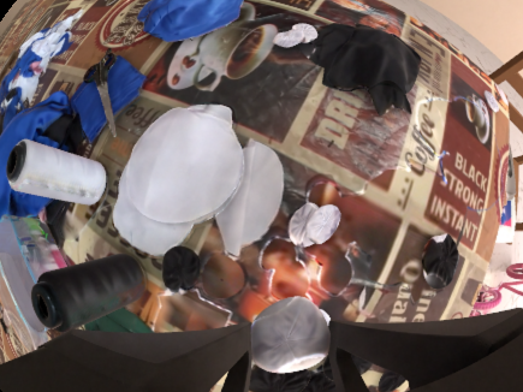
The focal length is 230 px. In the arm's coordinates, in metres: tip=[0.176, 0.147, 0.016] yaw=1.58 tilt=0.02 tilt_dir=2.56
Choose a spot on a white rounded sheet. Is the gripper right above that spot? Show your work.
White rounded sheet: at (262, 182)
Going straight down, the gripper lands at: (280, 279)
Offset right in the image ≈ -0.015 m
Offset up in the image ≈ 0.082 m
Image right, in the arm's axes = (cos(yaw), sin(yaw)) = (cos(1.58), sin(1.58)) = (-0.009, 1.000)
Image up, in the arm's axes = (-sin(yaw), cos(yaw)) = (-1.000, -0.009)
Move = offset right × image right + offset up × image up = -0.015 × (-0.009, 1.000) + 0.082 × (-1.000, -0.009) = (-0.082, -0.016) m
Target = tip + move = (0.176, 0.147) + (-0.082, -0.016) = (0.094, 0.131) m
Distance to move = √((-0.082)² + (-0.016)²) = 0.084 m
Lined up (within 0.02 m)? 0.084 ≥ 0.02, so no
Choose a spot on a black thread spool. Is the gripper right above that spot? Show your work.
Black thread spool: at (119, 287)
Going straight down, the gripper lands at: (280, 279)
Offset right in the image ≈ -0.125 m
Offset up in the image ≈ -0.004 m
Image right, in the arm's axes = (cos(yaw), sin(yaw)) = (cos(1.58), sin(1.58)) = (-0.009, 1.000)
Image up, in the arm's axes = (-sin(yaw), cos(yaw)) = (-1.000, -0.009)
Move = offset right × image right + offset up × image up = -0.125 × (-0.009, 1.000) + (-0.004) × (-1.000, -0.009) = (0.005, -0.125) m
Target = tip + move = (0.176, 0.147) + (0.005, -0.125) = (0.181, 0.022) m
Distance to move = √(0.005² + (-0.125)²) = 0.125 m
Lined up (within 0.02 m)? 0.125 ≥ 0.02, so no
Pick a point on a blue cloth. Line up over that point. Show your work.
Blue cloth: at (176, 12)
Going straight down, the gripper lands at: (280, 279)
Offset right in the image ≈ -0.126 m
Offset up in the image ≈ 0.302 m
Image right, in the arm's axes = (cos(yaw), sin(yaw)) = (cos(1.58), sin(1.58)) = (-0.009, 1.000)
Image up, in the arm's axes = (-sin(yaw), cos(yaw)) = (-1.000, -0.009)
Move = offset right × image right + offset up × image up = -0.126 × (-0.009, 1.000) + 0.302 × (-1.000, -0.009) = (-0.301, -0.129) m
Target = tip + move = (0.176, 0.147) + (-0.301, -0.129) = (-0.125, 0.018) m
Distance to move = √((-0.301)² + (-0.129)²) = 0.327 m
Lined up already (within 0.02 m)? 0.327 ≥ 0.02, so no
